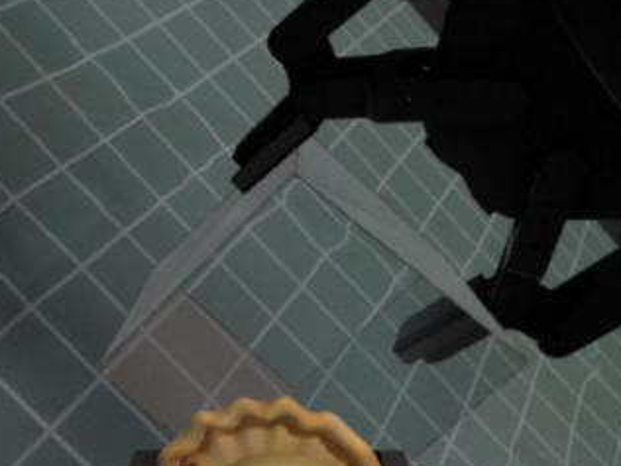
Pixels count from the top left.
Query: The surface at column 610, row 42 — depth in cm?
Result: 20.2 cm.
Query: The surface at column 250, row 431 — depth in cm?
Result: 15.5 cm.
Query: The surface at column 616, row 107 — depth in cm?
Result: 23.3 cm.
Query: The surface at column 586, row 319 — depth in cm?
Result: 26.6 cm.
Query: The surface at column 431, row 126 — depth in cm?
Result: 25.1 cm.
Query: The surface at column 494, row 54 — depth in cm?
Result: 23.5 cm.
Query: What's the straight distance from the surface at column 586, row 319 over to the surface at column 494, row 54 in cm?
Result: 9.1 cm.
